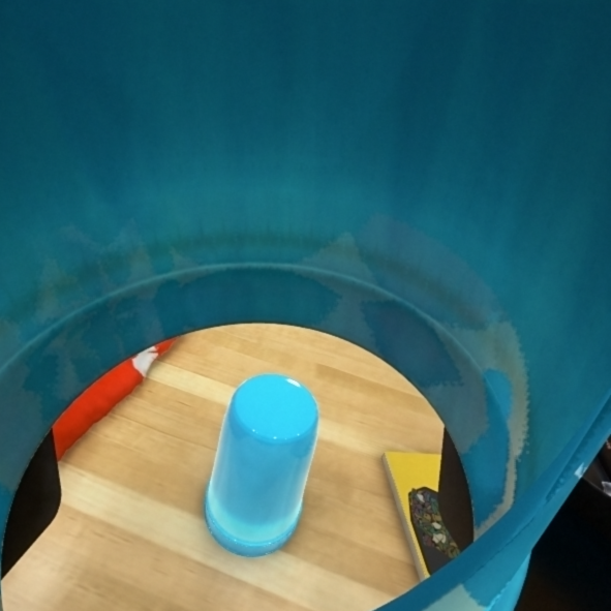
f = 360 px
Looking down the gripper's axis, how far ahead of the tips is the light blue cup near (251, 515), in centimetres? Digits only. 13.0
